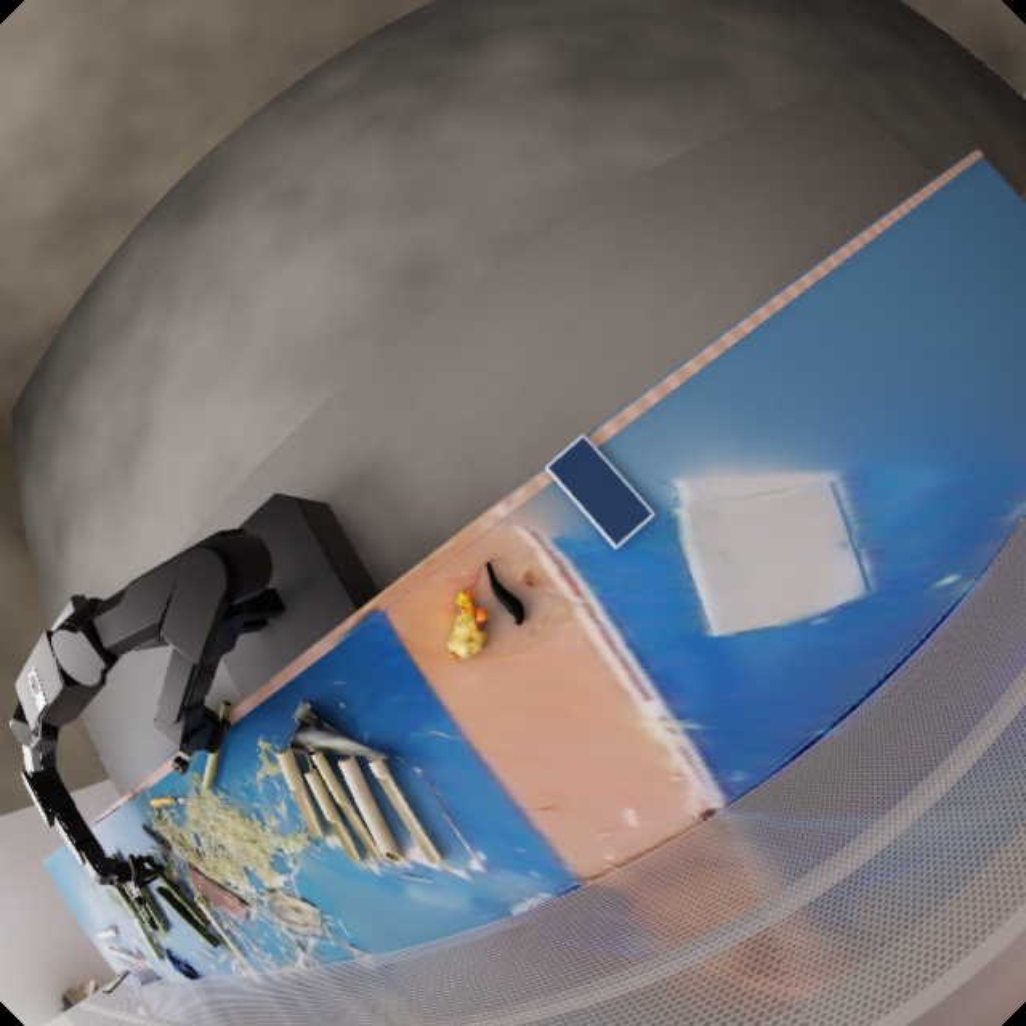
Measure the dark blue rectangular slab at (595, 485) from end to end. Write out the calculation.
True size ≈ 15.8 cm
Opposite edges: (564, 450), (636, 532)
Size in pixels = √((636 − 564)² + (532 − 450)²) = 109 px
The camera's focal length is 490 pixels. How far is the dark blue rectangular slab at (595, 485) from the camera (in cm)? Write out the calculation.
Distance = focal length × true size ÷ size in pixels = 490 × 15.8 ÷ 109 = 71.0 cm
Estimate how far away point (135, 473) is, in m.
1.946
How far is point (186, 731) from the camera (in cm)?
59.9
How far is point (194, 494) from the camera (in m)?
1.843
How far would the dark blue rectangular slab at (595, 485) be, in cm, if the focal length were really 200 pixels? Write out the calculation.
Distance = focal length × true size ÷ size in pixels = 200 × 15.8 ÷ 109 = 29.0 cm
